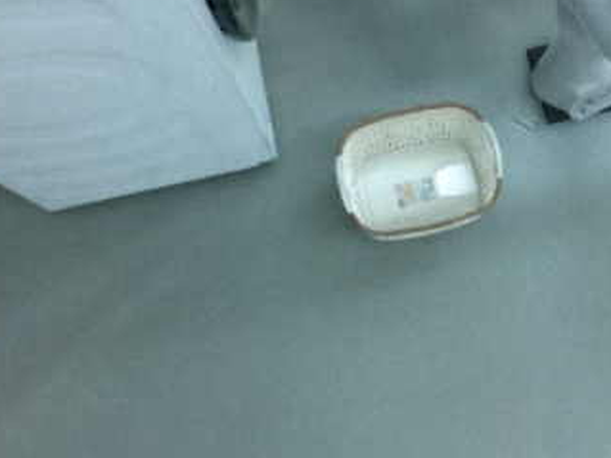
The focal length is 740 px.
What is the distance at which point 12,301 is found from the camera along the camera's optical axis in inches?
61.99

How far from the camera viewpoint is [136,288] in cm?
154.0

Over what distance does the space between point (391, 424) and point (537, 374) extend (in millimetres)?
293

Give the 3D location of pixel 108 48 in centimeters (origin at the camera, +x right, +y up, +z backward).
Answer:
(-26.1, 24.3, -103.4)

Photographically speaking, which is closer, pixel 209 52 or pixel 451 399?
pixel 209 52

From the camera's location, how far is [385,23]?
1599 mm

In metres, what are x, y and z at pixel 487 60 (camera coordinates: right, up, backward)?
(0.392, 0.362, -1.542)

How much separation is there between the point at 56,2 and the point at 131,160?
50.7cm

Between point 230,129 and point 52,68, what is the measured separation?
1.175 feet

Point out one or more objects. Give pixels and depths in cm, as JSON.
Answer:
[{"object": "cream basket", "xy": [412, 173], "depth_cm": 150.0}]

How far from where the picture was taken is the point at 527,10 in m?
1.555

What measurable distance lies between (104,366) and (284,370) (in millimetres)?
353

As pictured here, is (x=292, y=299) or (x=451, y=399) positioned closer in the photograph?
(x=451, y=399)

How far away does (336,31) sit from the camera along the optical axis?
5.291ft

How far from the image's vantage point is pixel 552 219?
4.716 ft

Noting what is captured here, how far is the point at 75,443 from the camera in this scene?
1484 mm

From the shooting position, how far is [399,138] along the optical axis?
1.483 meters

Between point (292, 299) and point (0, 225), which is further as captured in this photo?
point (0, 225)
